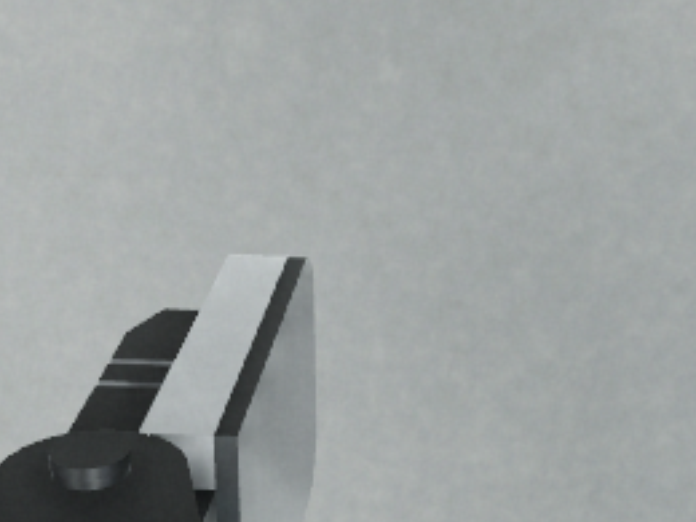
<question>Now find how far the point at (116, 306) is from the point at (22, 341).
(A) 13 mm
(B) 6 mm
(C) 27 mm
(D) 56 mm</question>
<answer>C</answer>
<question>How far apart, point to point, are the point at (148, 226) and the point at (515, 317)?
(A) 184 mm
(B) 95 mm
(C) 49 mm</question>
<answer>B</answer>
<question>Estimate the distance between the camera and the point at (148, 226).
(A) 467 mm
(B) 271 mm</question>
<answer>A</answer>
<question>what's the real distance the point at (424, 426) to the point at (501, 263)
(A) 49 mm
(B) 108 mm</question>
<answer>A</answer>
